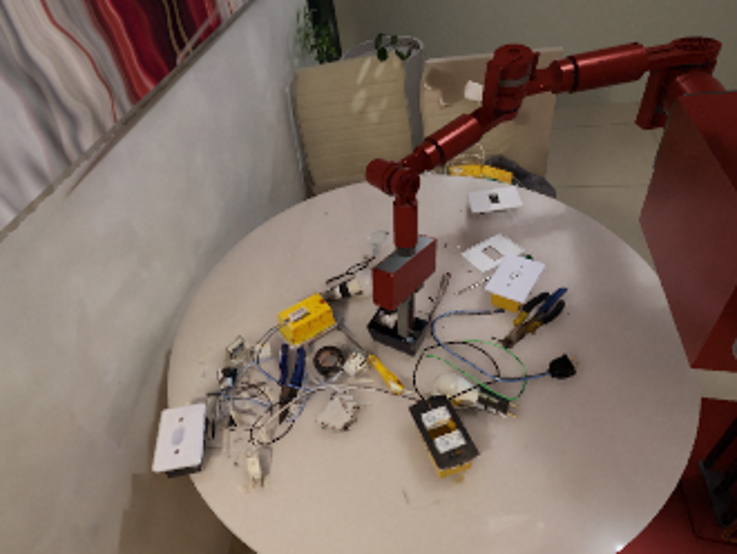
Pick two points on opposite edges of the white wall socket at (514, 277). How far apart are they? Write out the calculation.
Real size: about 11.9 cm
Edge pixels: (498, 308), (524, 259)
Size in the image = sqrt((524 - 498)^2 + (308 - 259)^2) = 55 px
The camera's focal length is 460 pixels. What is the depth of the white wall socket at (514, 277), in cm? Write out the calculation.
Depth = focal length * real size / size in the image = 460 * 11.9 / 55 = 99.5 cm
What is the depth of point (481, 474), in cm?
73.7
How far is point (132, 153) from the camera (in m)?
1.029
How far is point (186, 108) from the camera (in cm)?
123.1
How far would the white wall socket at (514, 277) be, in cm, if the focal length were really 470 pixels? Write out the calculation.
Depth = focal length * real size / size in the image = 470 * 11.9 / 55 = 101.7 cm
